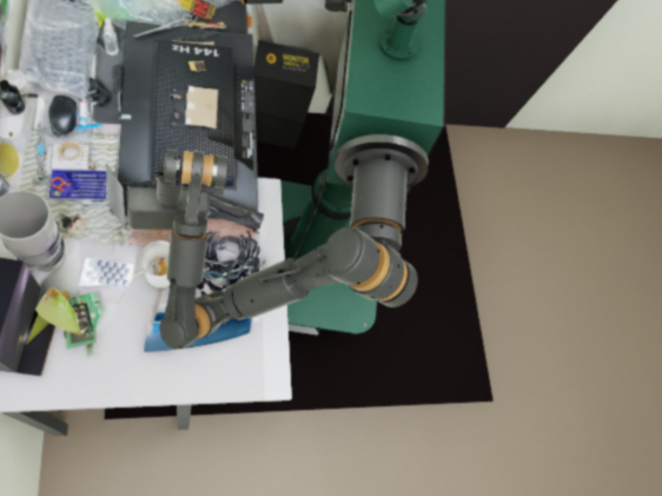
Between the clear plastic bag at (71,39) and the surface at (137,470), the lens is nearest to the clear plastic bag at (71,39).
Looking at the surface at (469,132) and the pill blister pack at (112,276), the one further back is the surface at (469,132).
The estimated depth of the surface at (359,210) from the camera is 0.98 m.
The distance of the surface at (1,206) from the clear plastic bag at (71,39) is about 0.54 m.
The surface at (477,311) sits 2.28 m from the camera.
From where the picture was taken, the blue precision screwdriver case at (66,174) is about 1.33 m away.
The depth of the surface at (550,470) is 2.11 m.
